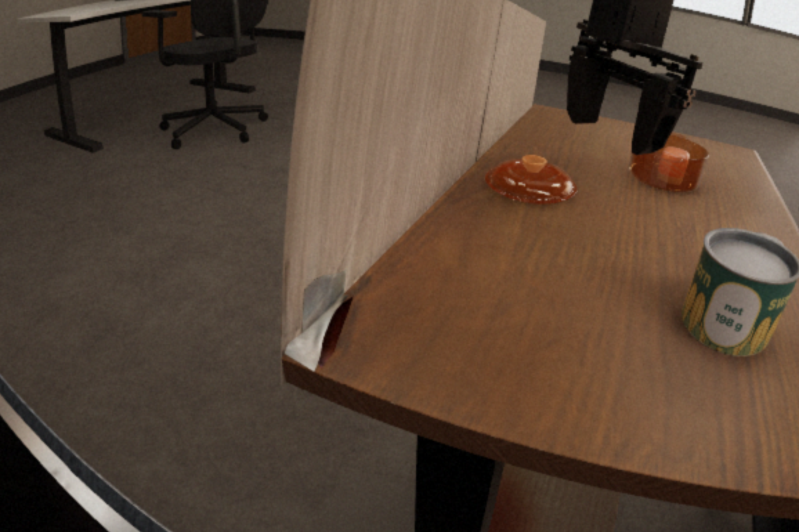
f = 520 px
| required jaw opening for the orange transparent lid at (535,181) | 3.2 inches. |
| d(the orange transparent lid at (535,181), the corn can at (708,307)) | 8.2 inches. |
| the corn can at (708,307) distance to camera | 11.1 inches. |
